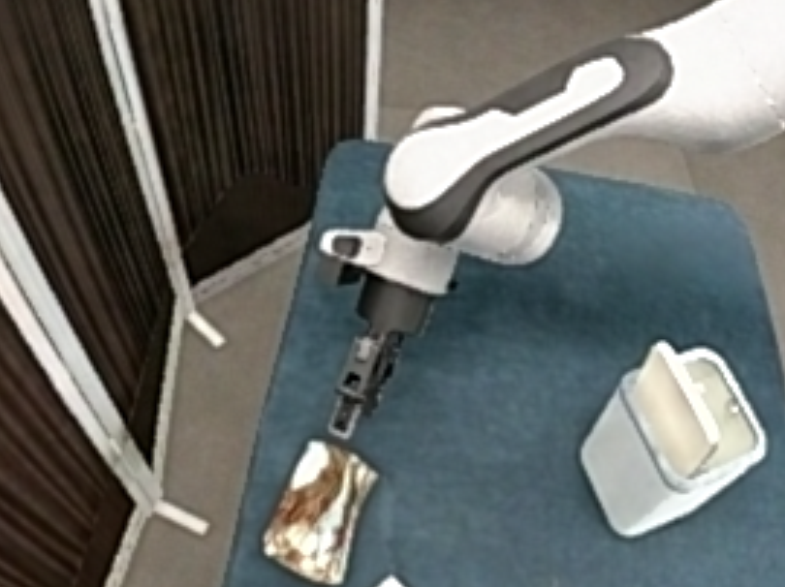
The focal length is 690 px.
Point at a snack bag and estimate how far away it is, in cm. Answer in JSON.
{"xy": [318, 550], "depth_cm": 70.0}
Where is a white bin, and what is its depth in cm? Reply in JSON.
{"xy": [655, 417], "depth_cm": 62.1}
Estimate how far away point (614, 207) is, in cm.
100.1
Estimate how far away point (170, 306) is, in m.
1.660
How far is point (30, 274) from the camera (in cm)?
84.8
